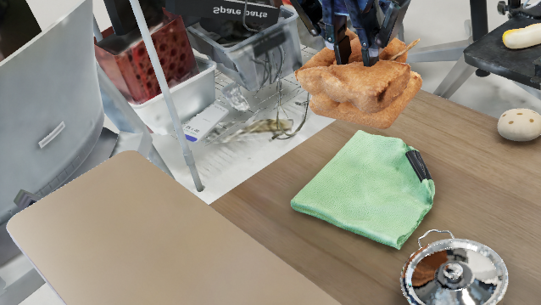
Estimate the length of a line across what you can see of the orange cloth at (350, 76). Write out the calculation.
Physical span ≈ 13.6 cm
Edge pixels: (298, 69), (421, 87)
Span in the image = √((421 − 298)² + (87 − 69)²) = 124 px
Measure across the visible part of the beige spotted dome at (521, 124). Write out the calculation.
Physical span ≈ 4.2 cm
Edge pixels: (521, 108), (521, 141)
Span in the image = 141 − 108 = 33 px
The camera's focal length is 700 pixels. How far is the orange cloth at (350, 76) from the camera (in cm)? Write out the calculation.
Depth = focal length × physical span ÷ span in the image = 700 × 13.6 ÷ 124 = 76.8 cm
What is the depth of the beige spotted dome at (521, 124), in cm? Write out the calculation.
Depth = focal length × physical span ÷ span in the image = 700 × 4.2 ÷ 33 = 89.1 cm
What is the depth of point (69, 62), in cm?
128.9
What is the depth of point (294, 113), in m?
2.333
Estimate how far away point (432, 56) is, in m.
2.266
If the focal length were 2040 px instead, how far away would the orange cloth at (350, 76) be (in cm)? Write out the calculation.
Depth = focal length × physical span ÷ span in the image = 2040 × 13.6 ÷ 124 = 223.7 cm
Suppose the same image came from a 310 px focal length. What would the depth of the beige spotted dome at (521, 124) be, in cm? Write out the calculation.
Depth = focal length × physical span ÷ span in the image = 310 × 4.2 ÷ 33 = 39.5 cm
